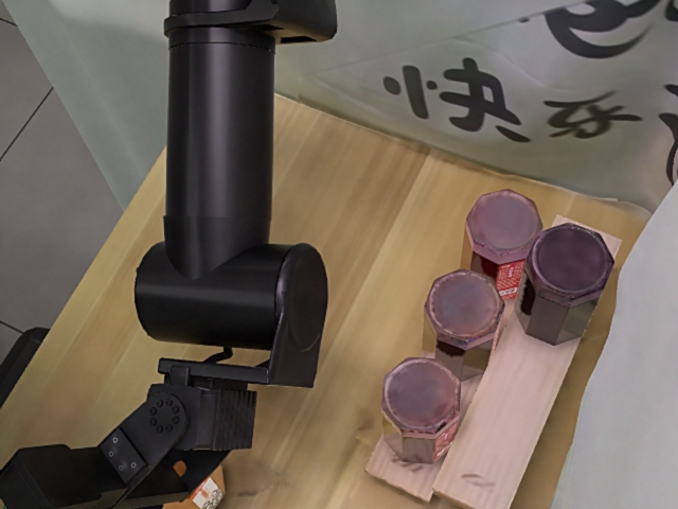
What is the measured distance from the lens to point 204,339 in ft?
2.258

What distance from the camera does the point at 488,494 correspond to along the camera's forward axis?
83.4 cm

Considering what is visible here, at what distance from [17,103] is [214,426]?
5.229 feet

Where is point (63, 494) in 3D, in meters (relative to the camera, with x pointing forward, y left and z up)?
(0.591, 0.167, -0.145)

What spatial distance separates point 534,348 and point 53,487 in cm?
46.3

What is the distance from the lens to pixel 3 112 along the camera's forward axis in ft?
6.796

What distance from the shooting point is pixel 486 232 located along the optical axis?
0.879 metres

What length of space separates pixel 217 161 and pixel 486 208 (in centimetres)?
31.2

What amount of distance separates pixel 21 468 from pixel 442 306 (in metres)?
0.394

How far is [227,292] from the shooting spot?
662 mm

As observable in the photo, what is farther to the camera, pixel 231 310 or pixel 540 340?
pixel 540 340

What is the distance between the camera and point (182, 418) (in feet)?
2.105

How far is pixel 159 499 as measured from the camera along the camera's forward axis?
70.0cm

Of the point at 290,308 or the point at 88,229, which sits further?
the point at 88,229

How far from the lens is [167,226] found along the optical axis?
68.7cm

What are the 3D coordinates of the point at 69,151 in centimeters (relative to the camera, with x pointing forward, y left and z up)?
(202.1, 55.9, 21.4)

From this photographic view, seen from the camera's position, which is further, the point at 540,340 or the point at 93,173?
the point at 93,173

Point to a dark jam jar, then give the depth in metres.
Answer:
(540, 310), 0.830 metres
